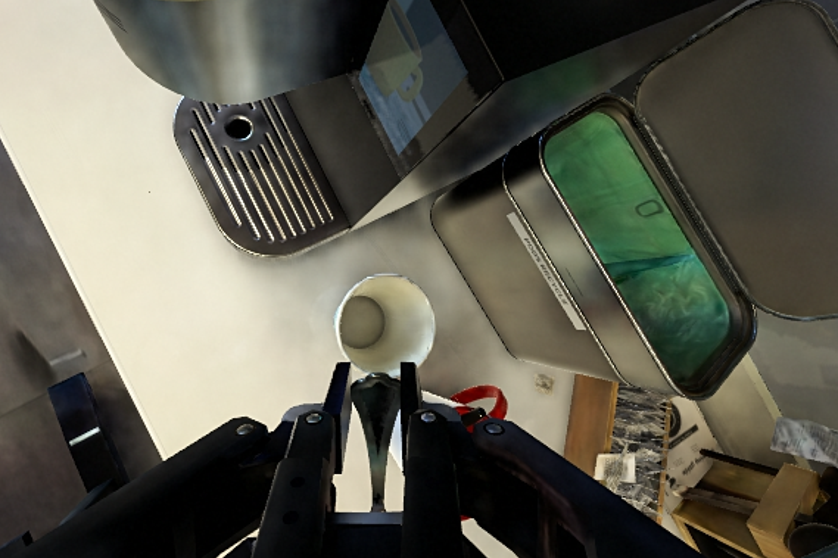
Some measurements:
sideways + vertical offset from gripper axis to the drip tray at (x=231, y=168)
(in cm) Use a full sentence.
In the gripper frame, pointing the fingers straight at the drip tray at (x=231, y=168) calls for a shift of 15.5 cm left and 10.2 cm up.

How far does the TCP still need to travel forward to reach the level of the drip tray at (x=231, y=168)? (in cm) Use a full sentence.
The forward distance from the fingertips along the gripper's axis to the drip tray at (x=231, y=168) is 23.9 cm.

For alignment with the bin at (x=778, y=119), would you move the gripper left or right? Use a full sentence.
Aligning the TCP with the bin at (x=778, y=119) requires a shift to the right.

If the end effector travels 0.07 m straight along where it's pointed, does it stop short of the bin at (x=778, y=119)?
Yes.

